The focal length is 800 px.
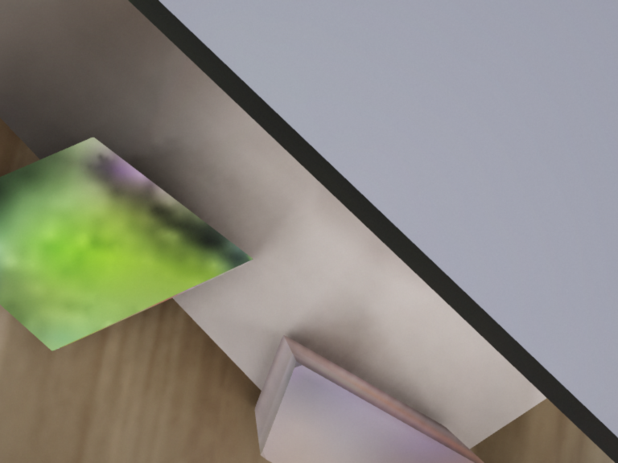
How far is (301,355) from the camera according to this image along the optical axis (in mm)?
311

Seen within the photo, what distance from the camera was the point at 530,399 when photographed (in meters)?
0.368

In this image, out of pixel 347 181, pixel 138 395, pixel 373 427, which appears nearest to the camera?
pixel 347 181

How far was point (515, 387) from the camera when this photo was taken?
14.47 inches

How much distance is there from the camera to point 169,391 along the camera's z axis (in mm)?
351

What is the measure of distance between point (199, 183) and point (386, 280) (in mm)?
95

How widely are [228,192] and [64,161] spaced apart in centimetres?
8.3

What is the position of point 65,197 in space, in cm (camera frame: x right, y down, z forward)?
(-8.9, -1.2, 29.4)

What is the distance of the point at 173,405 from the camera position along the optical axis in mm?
351

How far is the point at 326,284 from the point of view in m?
0.361

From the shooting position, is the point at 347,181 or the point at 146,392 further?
the point at 146,392

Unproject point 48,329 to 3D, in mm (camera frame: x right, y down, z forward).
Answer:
(-94, 36, 291)

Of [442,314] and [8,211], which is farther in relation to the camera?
[442,314]

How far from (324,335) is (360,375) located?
0.080ft

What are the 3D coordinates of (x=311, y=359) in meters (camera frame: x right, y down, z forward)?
(0.001, 0.051, 0.319)

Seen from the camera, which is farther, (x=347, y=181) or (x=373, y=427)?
(x=373, y=427)

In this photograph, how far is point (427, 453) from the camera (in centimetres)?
28.5

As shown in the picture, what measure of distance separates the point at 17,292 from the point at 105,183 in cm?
5.0

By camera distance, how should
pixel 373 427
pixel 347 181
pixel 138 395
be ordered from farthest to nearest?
1. pixel 138 395
2. pixel 373 427
3. pixel 347 181

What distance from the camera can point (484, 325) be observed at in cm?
23.8

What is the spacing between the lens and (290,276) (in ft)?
1.177

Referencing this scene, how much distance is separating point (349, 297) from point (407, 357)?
0.038 meters

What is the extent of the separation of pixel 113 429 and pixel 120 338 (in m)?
0.039
